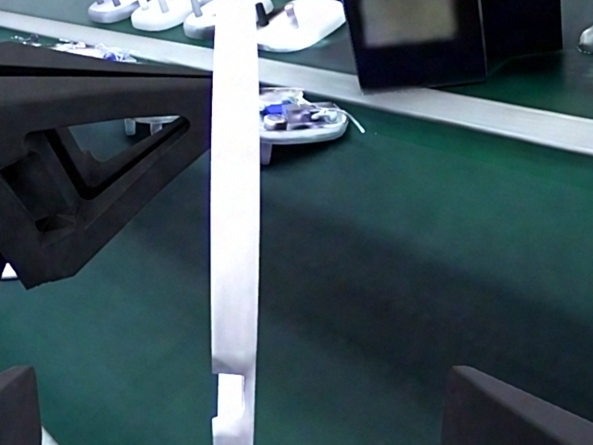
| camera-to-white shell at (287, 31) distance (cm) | 82 |
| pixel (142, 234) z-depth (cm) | 62 |
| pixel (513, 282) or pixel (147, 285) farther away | pixel (147, 285) |
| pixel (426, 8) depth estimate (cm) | 61 |
